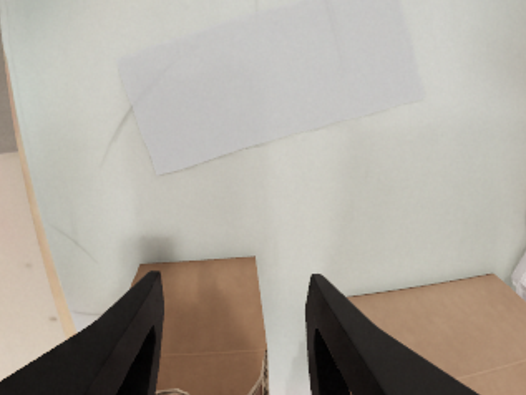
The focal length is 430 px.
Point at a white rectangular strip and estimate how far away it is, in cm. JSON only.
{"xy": [331, 45], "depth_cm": 33.6}
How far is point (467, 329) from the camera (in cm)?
32.2
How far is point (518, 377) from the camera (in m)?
0.26
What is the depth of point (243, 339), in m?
0.27
